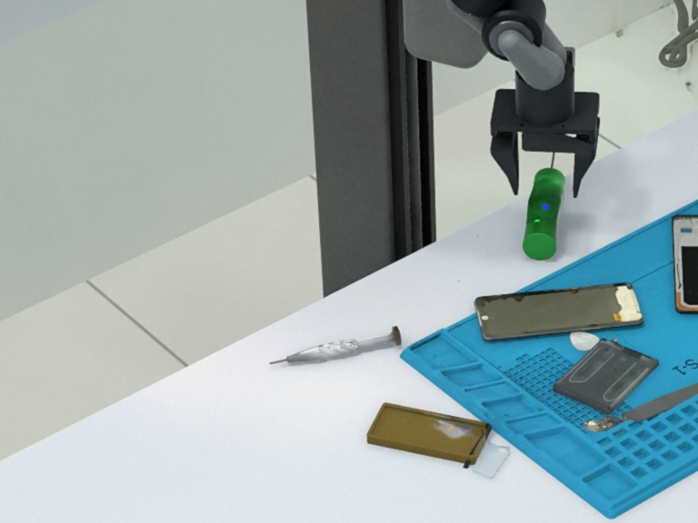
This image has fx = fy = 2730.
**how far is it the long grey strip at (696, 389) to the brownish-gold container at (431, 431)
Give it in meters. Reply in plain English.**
Estimated: 0.25m.

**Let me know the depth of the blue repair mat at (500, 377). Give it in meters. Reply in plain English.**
Approximately 2.55m.

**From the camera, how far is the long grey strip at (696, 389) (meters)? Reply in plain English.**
About 2.53m from the camera.

